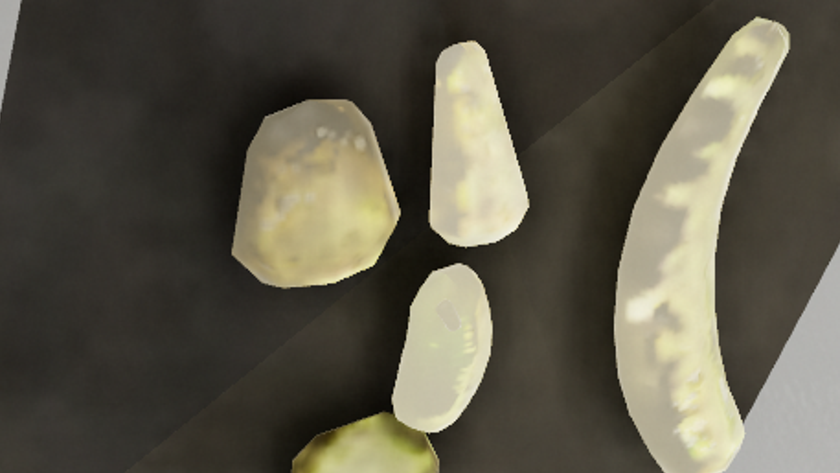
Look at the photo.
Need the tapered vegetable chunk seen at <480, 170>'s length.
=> Roughly 2.7 cm at its longest.
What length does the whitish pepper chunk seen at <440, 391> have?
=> Looks like 2.6 cm.
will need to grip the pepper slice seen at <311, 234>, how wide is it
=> It's about 2.1 cm across.
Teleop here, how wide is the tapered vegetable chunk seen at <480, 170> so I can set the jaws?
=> 1.1 cm, roughly.
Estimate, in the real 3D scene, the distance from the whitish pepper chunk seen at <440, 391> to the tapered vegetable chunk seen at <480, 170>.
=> Roughly 3.5 cm in a straight line.
